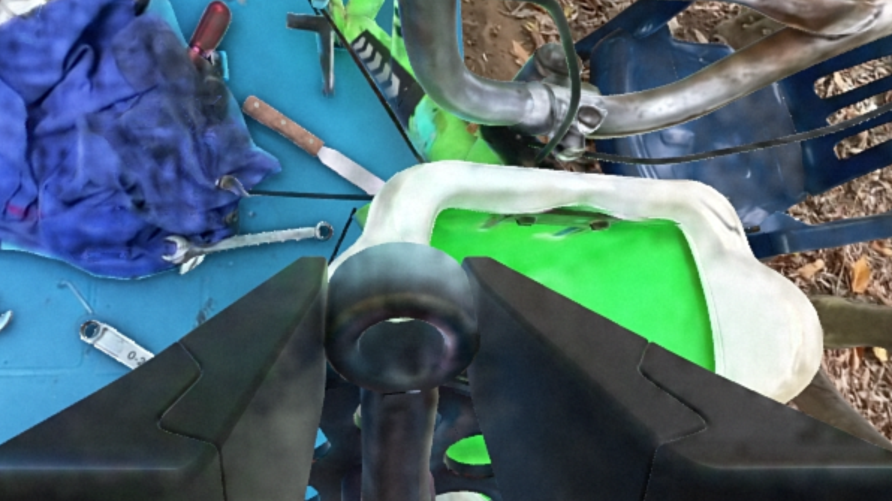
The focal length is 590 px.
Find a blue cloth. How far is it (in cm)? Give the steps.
Location: (124, 148)
Endpoints: (43, 4), (139, 277)
Span in pixels = √((139 - 43)² + (277 - 4)²) = 289 px
Actual span ≈ 23.8 cm
Depth = focal length × actual span / span in pixels = 590 × 23.8 / 289 = 48.6 cm
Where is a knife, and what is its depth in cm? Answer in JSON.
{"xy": [256, 108], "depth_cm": 58.2}
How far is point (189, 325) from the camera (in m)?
0.53
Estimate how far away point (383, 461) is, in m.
0.09
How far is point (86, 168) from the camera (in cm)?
46.5
